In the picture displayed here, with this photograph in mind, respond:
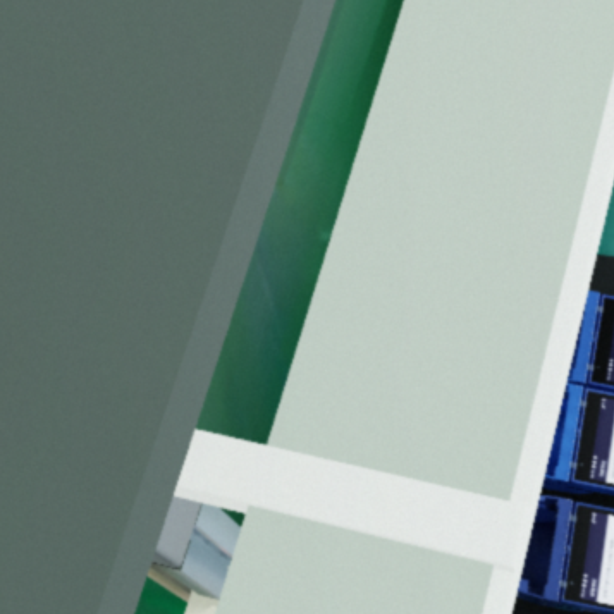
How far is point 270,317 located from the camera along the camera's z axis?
1373 mm

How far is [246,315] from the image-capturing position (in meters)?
1.380

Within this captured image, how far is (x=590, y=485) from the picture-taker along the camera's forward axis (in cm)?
119.2

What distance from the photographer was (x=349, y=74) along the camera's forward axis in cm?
144.8

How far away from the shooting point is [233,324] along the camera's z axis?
1380mm

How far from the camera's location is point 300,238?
4.580 ft

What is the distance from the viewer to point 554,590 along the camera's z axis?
3.817 ft
